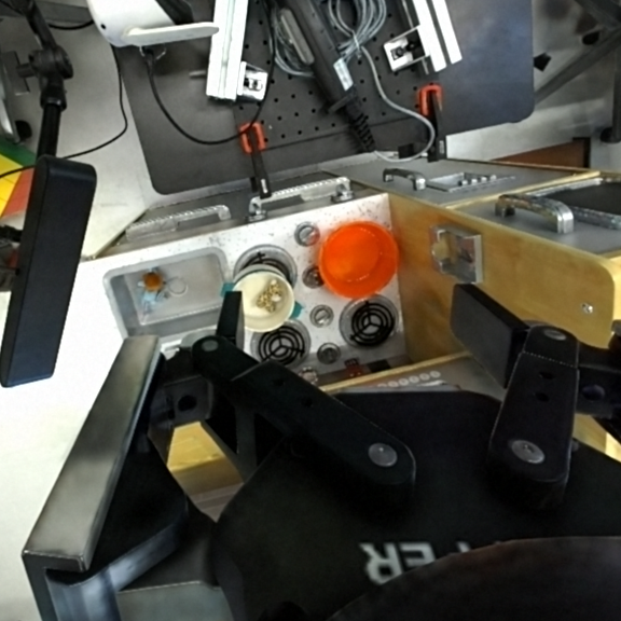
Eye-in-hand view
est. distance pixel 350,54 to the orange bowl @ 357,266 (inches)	16.4
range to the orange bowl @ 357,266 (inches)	31.1
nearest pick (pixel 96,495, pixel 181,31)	pixel 96,495
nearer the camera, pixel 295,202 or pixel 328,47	pixel 328,47
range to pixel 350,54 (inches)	17.9
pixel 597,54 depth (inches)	45.8
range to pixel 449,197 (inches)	25.5
